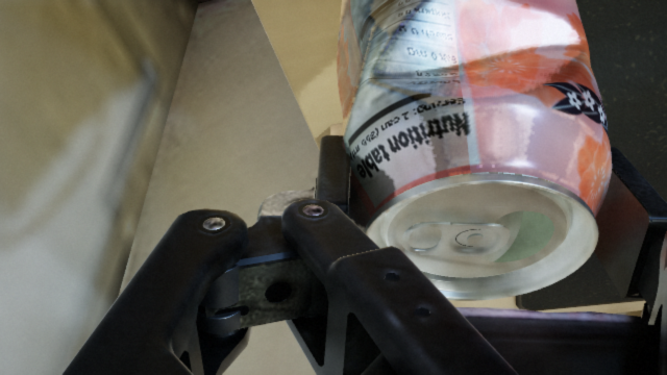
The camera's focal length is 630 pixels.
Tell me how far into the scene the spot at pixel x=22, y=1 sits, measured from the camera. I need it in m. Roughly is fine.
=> 0.65 meters
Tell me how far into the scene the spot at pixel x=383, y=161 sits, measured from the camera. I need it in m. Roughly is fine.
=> 0.14 meters
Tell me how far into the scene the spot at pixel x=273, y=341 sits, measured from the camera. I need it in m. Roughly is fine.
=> 0.63 meters
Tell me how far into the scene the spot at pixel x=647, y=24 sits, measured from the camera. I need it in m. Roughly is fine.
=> 0.31 meters
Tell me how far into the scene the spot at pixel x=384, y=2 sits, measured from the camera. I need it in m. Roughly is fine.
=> 0.17 meters
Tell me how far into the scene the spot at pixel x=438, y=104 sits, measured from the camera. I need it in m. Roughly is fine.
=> 0.13 meters
